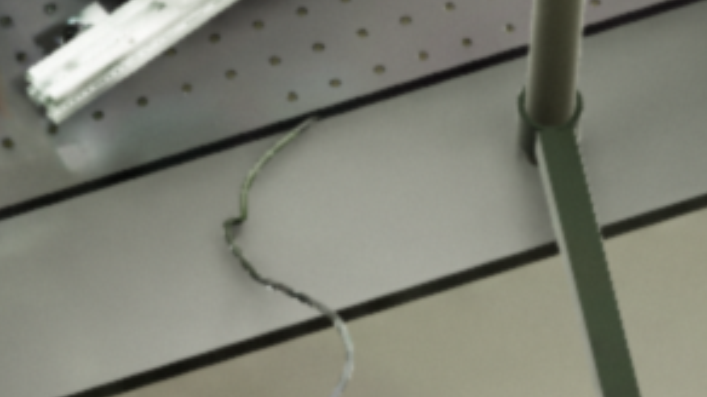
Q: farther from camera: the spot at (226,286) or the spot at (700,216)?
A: The spot at (700,216).
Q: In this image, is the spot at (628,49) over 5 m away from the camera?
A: No.
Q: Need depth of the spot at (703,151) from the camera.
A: About 2.72 m.
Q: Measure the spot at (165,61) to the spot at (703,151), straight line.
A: About 0.30 m.
